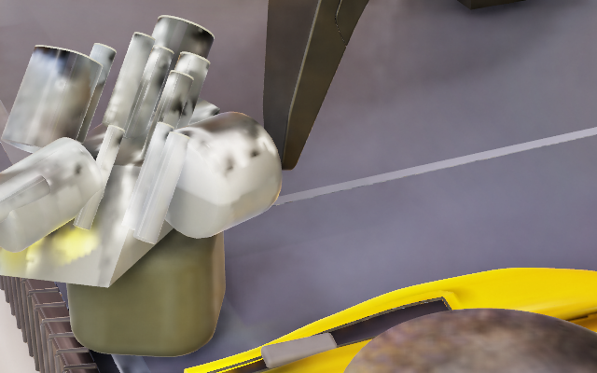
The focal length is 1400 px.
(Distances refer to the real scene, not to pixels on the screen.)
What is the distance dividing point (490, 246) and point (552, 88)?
111mm

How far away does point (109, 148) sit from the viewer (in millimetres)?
330

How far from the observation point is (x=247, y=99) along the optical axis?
48.8 centimetres

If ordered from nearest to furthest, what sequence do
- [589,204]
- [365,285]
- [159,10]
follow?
[365,285] < [589,204] < [159,10]

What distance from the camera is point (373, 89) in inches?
19.47

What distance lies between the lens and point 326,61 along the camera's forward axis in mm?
349

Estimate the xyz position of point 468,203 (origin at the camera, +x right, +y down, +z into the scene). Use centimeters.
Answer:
(5.2, 0.5, 42.5)

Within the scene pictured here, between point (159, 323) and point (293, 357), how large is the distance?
0.125 ft

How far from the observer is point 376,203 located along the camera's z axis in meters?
0.425

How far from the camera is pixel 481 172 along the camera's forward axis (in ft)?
1.450

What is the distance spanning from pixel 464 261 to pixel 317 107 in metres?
0.074

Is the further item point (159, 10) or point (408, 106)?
point (159, 10)

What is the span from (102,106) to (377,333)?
17.9cm

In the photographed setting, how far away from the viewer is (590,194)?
0.430 meters

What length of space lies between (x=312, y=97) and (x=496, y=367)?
0.127 meters

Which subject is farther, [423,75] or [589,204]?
[423,75]

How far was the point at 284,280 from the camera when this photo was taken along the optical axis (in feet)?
1.276

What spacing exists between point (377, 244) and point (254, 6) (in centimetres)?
18.4

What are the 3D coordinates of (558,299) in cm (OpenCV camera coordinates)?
(6.5, 2.9, 35.3)

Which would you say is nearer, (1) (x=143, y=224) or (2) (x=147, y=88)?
(1) (x=143, y=224)

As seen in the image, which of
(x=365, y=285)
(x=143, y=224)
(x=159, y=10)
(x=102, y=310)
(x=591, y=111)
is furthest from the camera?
(x=159, y=10)

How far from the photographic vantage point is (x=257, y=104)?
0.484 meters

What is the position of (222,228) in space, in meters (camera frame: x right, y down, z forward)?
(-0.017, 0.010, 0.322)
